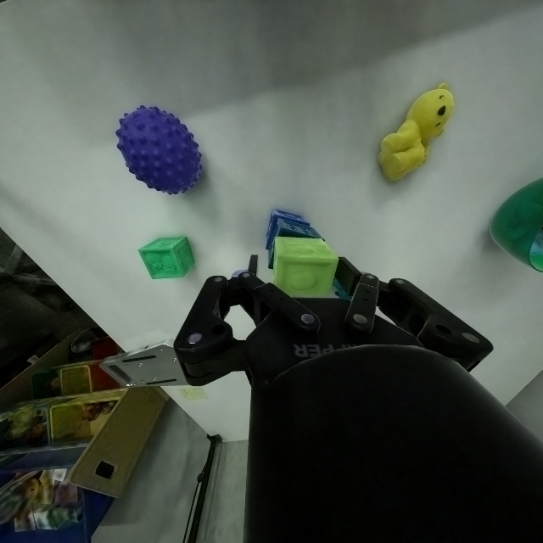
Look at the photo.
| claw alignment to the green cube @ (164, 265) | Left: 19.3 cm / down: 4.6 cm. |
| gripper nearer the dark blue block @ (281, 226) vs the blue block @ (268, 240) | The dark blue block. |
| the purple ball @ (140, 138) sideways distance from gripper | Left: 15.1 cm. |
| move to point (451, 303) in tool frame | Right: 39.5 cm / down: 17.6 cm / forward: 12.3 cm. |
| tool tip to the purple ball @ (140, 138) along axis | 5.2 cm. |
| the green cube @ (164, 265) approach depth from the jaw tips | 8.4 cm. |
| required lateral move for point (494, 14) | Right. |
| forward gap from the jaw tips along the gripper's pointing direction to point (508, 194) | 12.6 cm. |
